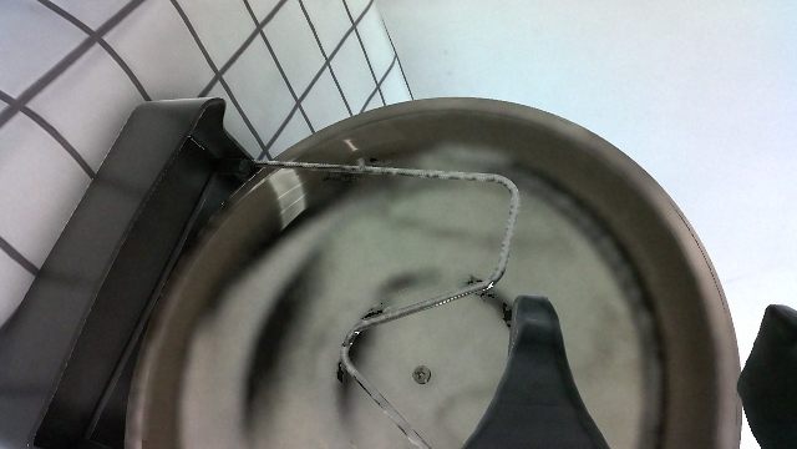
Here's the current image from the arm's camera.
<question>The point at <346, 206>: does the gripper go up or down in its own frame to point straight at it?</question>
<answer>down</answer>
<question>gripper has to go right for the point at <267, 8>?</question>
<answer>No.</answer>
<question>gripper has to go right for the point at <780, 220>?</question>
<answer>Yes.</answer>
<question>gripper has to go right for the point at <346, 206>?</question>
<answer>No.</answer>
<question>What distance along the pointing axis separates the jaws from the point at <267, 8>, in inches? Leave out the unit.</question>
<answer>8.1</answer>
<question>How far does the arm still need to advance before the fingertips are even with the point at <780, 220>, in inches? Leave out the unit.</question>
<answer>12.1</answer>
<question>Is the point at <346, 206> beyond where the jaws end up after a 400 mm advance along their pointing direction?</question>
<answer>No.</answer>
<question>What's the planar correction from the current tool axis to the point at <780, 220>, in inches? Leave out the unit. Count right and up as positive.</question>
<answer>[8.4, -4.1]</answer>
